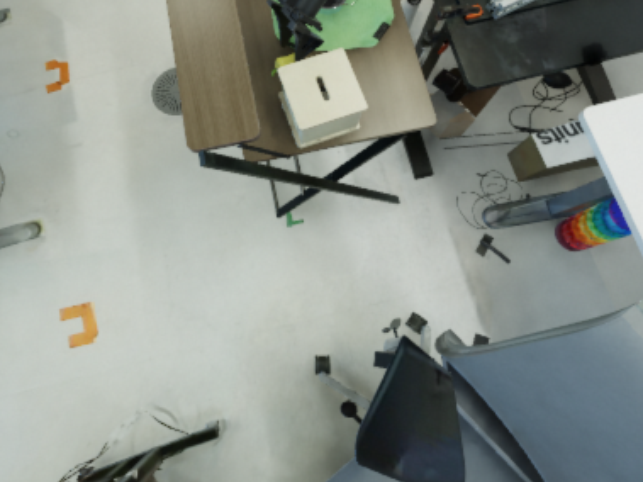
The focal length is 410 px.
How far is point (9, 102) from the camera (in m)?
1.80
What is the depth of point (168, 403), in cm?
146.1
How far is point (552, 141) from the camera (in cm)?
144.2
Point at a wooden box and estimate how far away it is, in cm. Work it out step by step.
Pixel: (345, 112)
Endpoints: (308, 57), (335, 137)
Size in pixels = sqrt((335 - 308)**2 + (137 - 57)**2) = 84 px
Real size ~ 18.2 cm
Depth = focal length * real size / size in pixels = 410 * 18.2 / 84 = 88.8 cm
